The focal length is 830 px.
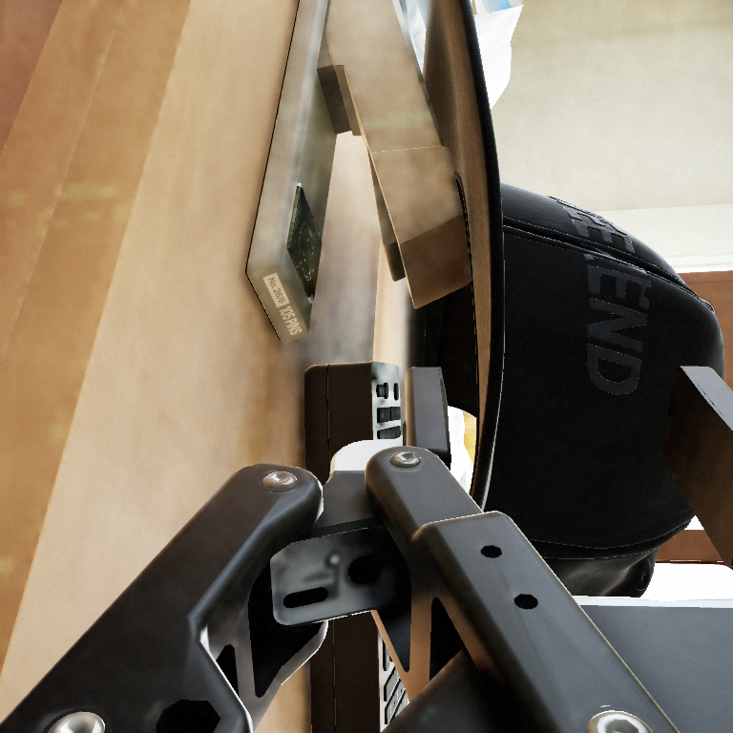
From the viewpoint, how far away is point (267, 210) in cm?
23.4

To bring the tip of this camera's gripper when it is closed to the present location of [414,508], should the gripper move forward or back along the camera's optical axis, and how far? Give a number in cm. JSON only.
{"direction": "back", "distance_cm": 6.0}

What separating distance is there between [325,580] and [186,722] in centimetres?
4.1

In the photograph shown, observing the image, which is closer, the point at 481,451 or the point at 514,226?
the point at 481,451

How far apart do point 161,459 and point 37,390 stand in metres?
0.035

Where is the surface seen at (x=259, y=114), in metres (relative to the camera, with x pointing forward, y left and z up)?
(0.242, 0.031, 0.073)

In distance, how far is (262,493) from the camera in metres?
0.114

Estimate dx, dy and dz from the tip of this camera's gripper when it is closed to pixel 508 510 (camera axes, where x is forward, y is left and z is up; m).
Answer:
(0.082, -0.005, -0.035)

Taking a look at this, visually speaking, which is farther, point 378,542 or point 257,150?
point 257,150

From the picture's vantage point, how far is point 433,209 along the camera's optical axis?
0.742 feet

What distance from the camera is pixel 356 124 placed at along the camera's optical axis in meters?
0.287

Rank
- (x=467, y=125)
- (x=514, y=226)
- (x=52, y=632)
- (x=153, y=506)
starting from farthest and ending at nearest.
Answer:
(x=514, y=226) > (x=467, y=125) > (x=153, y=506) > (x=52, y=632)

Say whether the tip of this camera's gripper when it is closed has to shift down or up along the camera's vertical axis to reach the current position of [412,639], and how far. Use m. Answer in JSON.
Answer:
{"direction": "down", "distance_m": 0.027}

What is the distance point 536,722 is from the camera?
2.84 inches

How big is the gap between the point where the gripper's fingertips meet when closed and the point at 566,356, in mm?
87

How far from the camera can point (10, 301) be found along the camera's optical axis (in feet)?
0.520

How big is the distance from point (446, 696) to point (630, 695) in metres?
0.018

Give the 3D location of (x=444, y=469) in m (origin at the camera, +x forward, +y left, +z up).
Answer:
(0.120, -0.011, -0.015)

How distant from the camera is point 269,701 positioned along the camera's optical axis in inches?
4.43

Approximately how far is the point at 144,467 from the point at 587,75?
1460 mm

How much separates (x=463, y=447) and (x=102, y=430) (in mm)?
706

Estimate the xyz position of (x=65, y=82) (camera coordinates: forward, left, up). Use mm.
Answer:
(189, 68, 64)

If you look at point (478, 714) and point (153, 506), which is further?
point (153, 506)

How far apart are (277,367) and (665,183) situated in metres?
1.203

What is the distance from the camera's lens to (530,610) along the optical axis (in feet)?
0.277

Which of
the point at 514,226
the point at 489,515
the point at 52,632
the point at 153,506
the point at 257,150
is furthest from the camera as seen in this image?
the point at 514,226

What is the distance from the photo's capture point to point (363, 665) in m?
0.268
